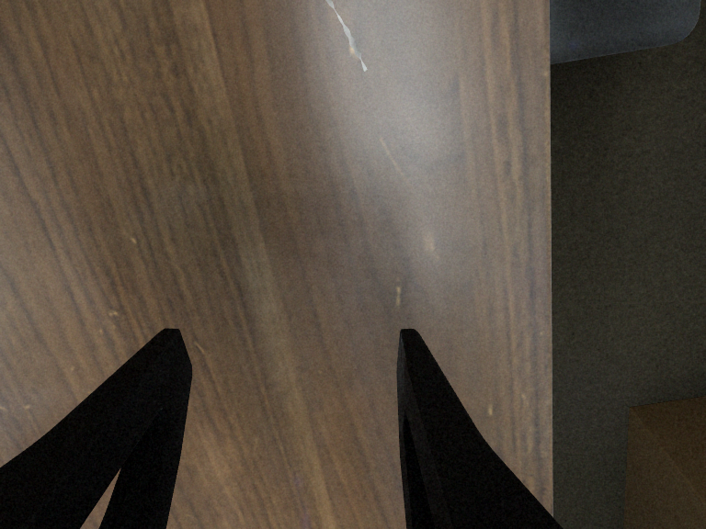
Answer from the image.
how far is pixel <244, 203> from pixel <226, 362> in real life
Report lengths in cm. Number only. 7.0
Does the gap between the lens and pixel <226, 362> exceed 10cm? Yes.
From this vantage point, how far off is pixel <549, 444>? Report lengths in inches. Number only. 9.2
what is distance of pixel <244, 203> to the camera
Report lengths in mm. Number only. 186
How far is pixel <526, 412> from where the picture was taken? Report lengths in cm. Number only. 22.7
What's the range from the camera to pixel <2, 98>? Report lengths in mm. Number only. 171
